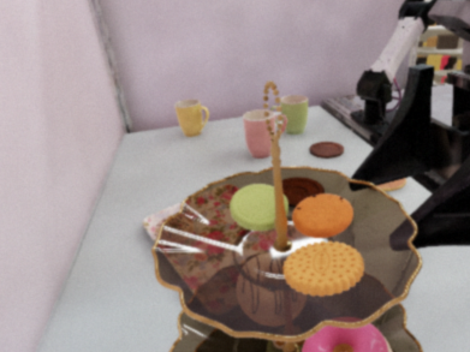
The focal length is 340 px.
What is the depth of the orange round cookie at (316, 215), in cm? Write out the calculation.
Real span: about 4.5 cm
Edge pixels: (292, 215), (353, 215)
Span in the image = 353 - 292 = 61 px
Distance from the camera = focal length * real span / span in the image = 340 * 4.5 / 61 = 25.1 cm
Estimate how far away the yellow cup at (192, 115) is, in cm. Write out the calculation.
Real span: about 12.1 cm
Edge pixels: (187, 99), (199, 134)
Span in the image = sqrt((199 - 187)^2 + (134 - 99)^2) = 37 px
Distance from the camera = focal length * real span / span in the image = 340 * 12.1 / 37 = 111.2 cm
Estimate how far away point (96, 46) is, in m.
1.02
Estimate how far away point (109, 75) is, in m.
1.10
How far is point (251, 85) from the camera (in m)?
1.23
